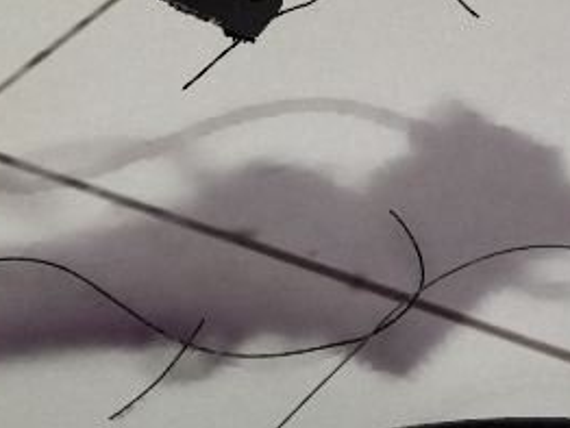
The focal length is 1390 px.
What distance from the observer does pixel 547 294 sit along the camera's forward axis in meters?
0.53

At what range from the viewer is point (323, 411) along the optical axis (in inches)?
19.20

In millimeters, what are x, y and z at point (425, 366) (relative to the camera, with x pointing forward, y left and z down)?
(503, -50, 54)

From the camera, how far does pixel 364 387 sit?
0.50 metres

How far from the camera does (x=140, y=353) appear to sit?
1.684 ft

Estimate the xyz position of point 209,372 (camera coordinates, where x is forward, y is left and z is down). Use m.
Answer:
(0.504, 0.027, 0.057)

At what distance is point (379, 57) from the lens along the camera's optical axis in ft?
2.17

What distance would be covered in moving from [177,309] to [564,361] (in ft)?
0.47

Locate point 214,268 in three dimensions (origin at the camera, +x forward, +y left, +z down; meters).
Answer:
(0.548, 0.028, 0.021)

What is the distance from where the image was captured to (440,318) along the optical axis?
1.711ft

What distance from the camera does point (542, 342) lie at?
0.51 meters

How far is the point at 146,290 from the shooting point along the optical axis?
54.0 centimetres

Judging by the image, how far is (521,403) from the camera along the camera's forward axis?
0.49m

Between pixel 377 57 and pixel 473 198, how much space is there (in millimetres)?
115
